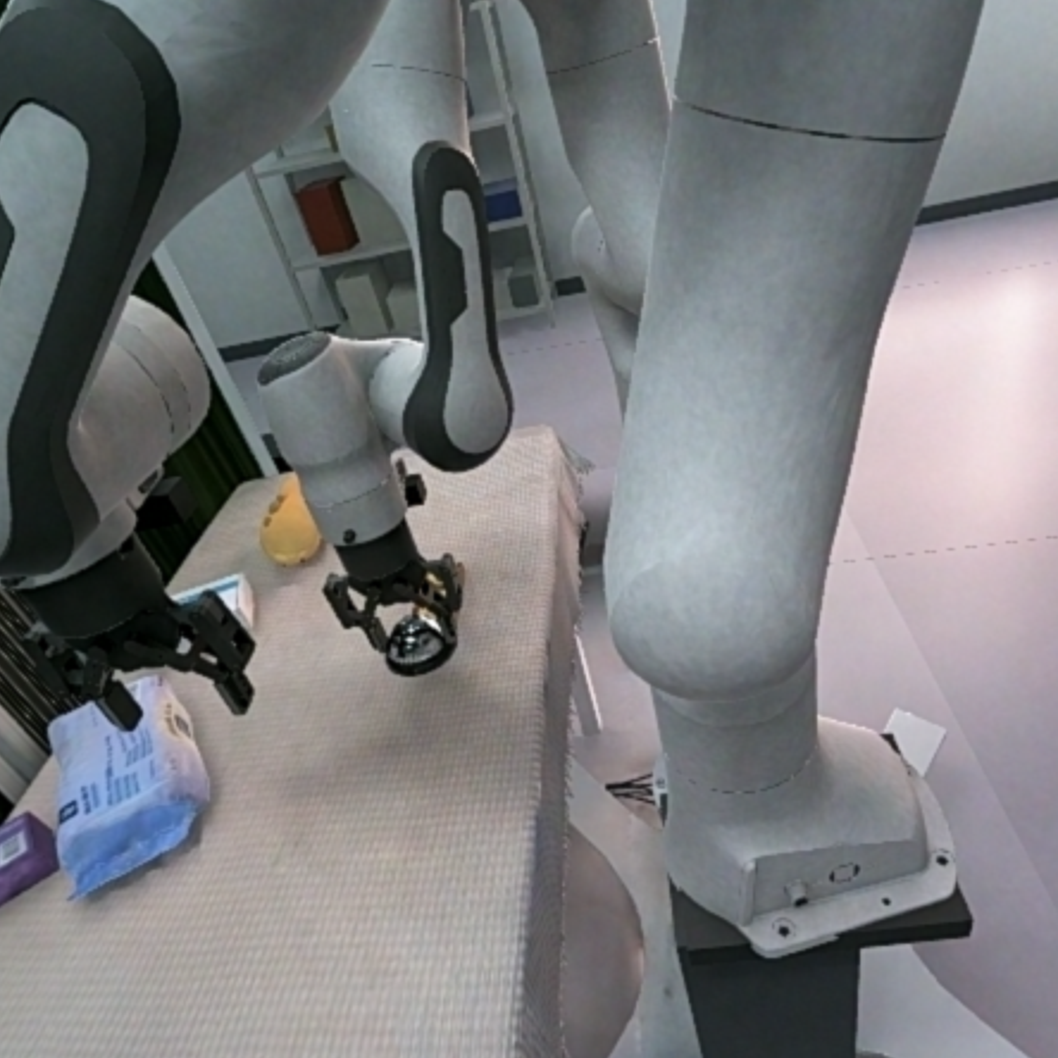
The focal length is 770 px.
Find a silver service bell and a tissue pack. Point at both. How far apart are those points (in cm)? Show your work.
Silver service bell: at (408, 656), depth ≈ 82.2 cm
Tissue pack: at (151, 775), depth ≈ 75.9 cm
Gap across the image ≈ 26.5 cm
Depth gap = 82.2 − 75.9 = 6.3 cm
Straight-line distance = √(gap across the image² + depth gap²) = √(26.5² + 6.3²) = 27.2 cm
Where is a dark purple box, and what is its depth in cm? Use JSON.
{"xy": [13, 873], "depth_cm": 73.5}
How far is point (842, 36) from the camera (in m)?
0.253
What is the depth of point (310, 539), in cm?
111.6
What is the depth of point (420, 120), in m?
0.592
